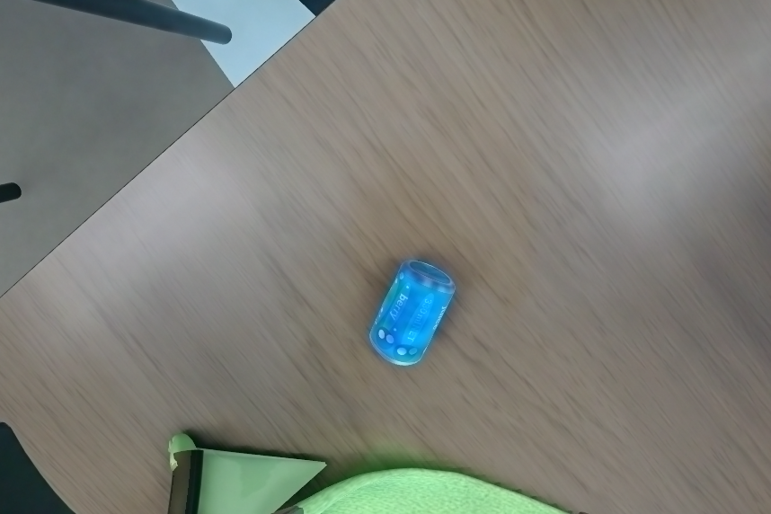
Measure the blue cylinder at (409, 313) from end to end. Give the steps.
Actual size ≈ 3.8 cm
Opposite edges: (387, 360), (433, 266)
Apparent size = √((433 - 387)² + (360 - 266)²) = 105 px
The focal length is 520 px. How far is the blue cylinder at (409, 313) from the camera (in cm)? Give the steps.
Depth = focal length × actual size / apparent size = 520 × 3.8 / 105 = 18.8 cm
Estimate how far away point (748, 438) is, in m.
0.214
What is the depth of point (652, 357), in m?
0.207
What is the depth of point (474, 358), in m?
0.212
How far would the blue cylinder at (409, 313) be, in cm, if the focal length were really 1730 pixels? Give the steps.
Depth = focal length × actual size / apparent size = 1730 × 3.8 / 105 = 62.6 cm
